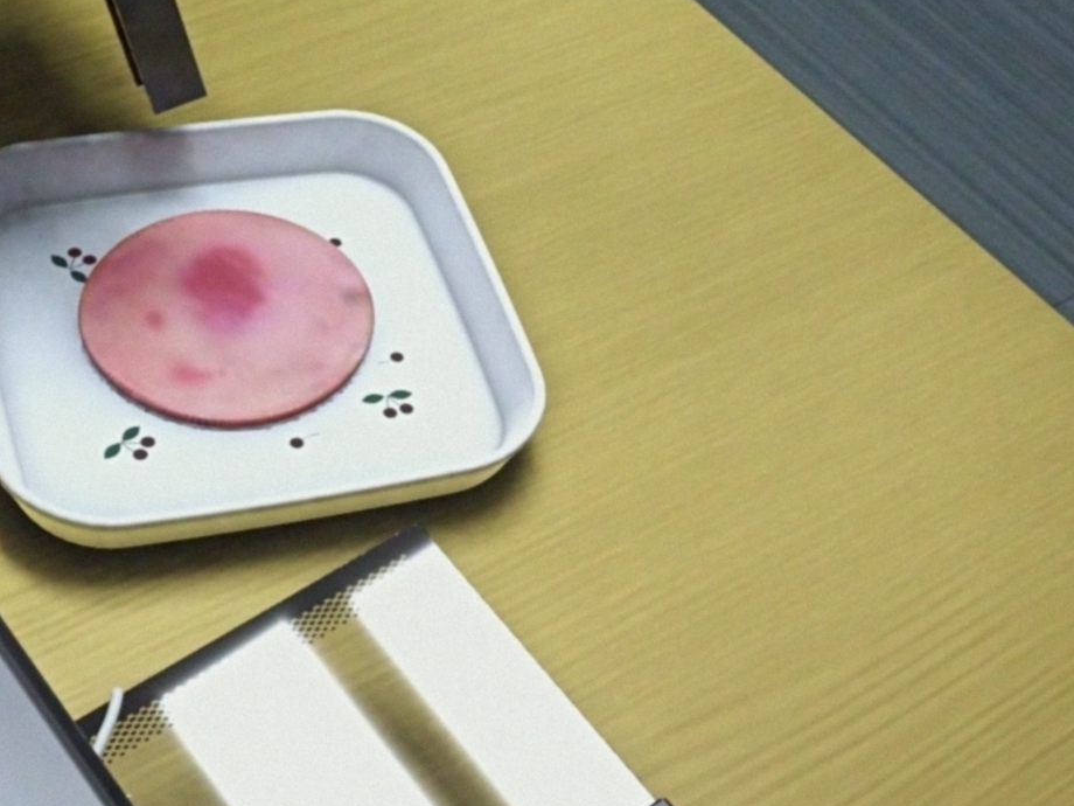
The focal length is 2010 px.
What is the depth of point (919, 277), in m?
0.629
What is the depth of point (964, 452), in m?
0.580
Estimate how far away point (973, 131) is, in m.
1.912
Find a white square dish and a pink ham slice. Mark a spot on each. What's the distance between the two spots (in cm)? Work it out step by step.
White square dish: at (13, 212), depth ≈ 58.7 cm
Pink ham slice: at (267, 325), depth ≈ 56.6 cm
Offset in the image plane ≈ 8.4 cm
Depth offset = 58.7 − 56.6 = 2.1 cm
Distance = √(offset in the image plane² + depth offset²) = √(8.4² + 2.1²) = 8.7 cm
